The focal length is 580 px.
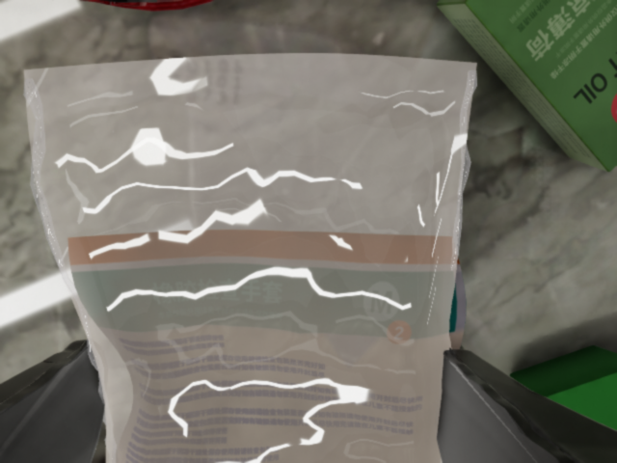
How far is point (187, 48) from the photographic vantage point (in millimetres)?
148

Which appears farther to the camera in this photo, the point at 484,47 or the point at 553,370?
the point at 553,370

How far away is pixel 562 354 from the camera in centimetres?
20.1

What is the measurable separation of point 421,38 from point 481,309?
3.48 inches

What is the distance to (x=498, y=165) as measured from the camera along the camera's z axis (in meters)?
0.173

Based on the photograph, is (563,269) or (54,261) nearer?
(54,261)

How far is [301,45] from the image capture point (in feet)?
0.500

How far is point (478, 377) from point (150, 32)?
0.112 meters

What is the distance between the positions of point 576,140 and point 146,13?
0.117 metres

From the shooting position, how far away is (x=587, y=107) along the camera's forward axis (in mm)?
150

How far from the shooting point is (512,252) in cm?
18.4

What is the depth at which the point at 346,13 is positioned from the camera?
0.152 m

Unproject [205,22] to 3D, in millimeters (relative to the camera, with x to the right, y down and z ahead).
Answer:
(-26, -53, 147)

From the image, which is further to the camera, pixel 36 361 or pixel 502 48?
pixel 36 361

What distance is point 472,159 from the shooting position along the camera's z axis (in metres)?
0.171

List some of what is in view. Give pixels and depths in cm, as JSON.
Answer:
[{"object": "clear medical packet", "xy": [265, 274], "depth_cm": 11.9}]

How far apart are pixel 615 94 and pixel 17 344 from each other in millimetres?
178

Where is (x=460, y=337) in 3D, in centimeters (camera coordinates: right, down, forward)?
(3.3, 2.3, 12.7)
